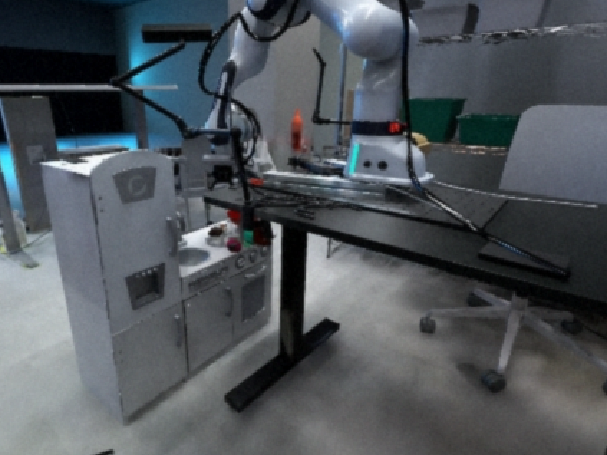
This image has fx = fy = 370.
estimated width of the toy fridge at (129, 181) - 0.23 meters
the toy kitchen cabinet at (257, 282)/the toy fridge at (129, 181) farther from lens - the toy kitchen cabinet
